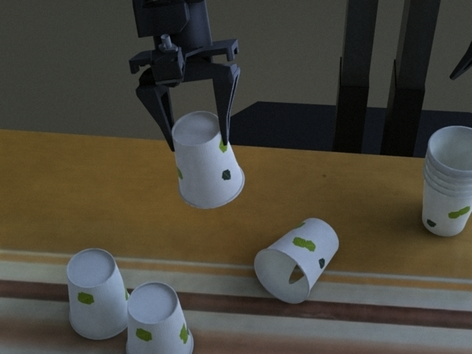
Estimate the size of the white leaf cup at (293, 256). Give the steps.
Real size: about 10.1 cm
Opposite edges: (271, 293), (317, 218)
Apparent size = sqrt((317 - 271)^2 + (293 - 218)^2) = 88 px
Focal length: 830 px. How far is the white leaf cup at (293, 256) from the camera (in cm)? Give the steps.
Distance = focal length * real size / apparent size = 830 * 10.1 / 88 = 95.3 cm
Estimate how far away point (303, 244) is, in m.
0.921
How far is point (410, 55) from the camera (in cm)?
136.0
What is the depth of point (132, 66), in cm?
80.8
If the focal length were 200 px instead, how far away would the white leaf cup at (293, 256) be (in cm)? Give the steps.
Distance = focal length * real size / apparent size = 200 * 10.1 / 88 = 23.0 cm
